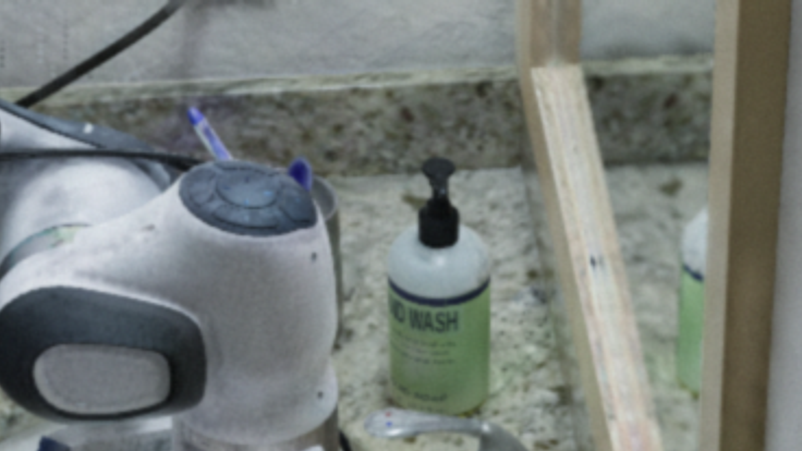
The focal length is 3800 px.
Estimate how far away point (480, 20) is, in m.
2.694
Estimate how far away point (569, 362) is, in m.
2.504
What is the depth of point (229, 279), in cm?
190.9
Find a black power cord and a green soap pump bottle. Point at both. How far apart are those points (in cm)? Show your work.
Black power cord: pixel (83, 66), depth ~ 256.5 cm
Green soap pump bottle: pixel (450, 369), depth ~ 249.0 cm
Gap across the image ~ 32.4 cm
Depth gap = 256.5 - 249.0 = 7.5 cm
Straight-line distance = sqrt(gap across the image**2 + depth gap**2) = sqrt(32.4**2 + 7.5**2) = 33.3 cm
